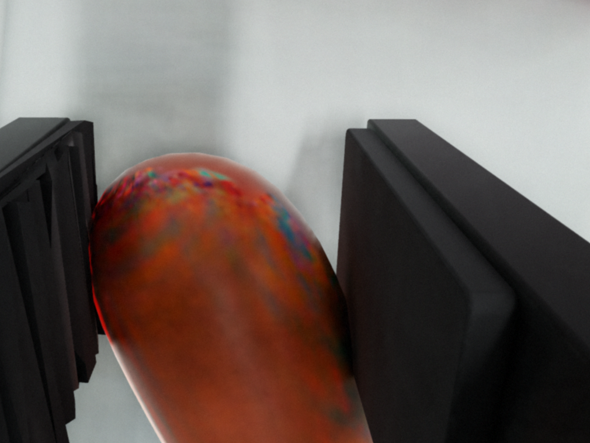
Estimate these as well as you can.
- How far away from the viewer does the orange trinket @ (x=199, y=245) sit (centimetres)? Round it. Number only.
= 6
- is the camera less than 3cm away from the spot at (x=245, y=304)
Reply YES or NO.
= NO.
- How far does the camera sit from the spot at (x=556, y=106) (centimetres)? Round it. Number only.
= 10
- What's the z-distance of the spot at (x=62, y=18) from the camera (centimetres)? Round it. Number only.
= 10
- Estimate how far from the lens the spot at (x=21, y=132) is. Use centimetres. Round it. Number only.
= 7
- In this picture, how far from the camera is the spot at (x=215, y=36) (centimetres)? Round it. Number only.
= 10
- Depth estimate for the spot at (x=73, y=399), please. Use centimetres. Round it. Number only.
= 6
